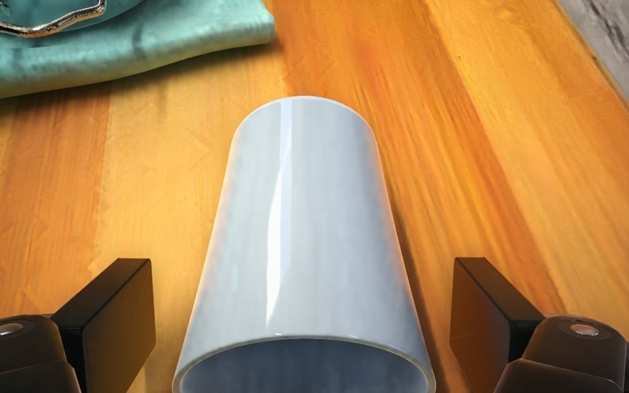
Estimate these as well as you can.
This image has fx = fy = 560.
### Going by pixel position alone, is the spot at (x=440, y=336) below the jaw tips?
Yes.

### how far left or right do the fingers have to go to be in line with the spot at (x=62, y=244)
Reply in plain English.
Maybe 67 millimetres left.

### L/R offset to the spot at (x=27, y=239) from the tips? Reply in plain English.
Roughly 77 millimetres left.

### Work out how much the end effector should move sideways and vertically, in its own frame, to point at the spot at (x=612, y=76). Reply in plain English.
It's 105 millimetres right and 49 millimetres up in the gripper's frame.

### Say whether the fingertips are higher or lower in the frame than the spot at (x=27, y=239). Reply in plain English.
In the frame, the fingertips appear lower than the spot at (x=27, y=239).

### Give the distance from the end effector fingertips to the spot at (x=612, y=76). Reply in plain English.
136 millimetres, roughly.

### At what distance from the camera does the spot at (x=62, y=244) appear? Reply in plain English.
The spot at (x=62, y=244) sits about 154 millimetres away.

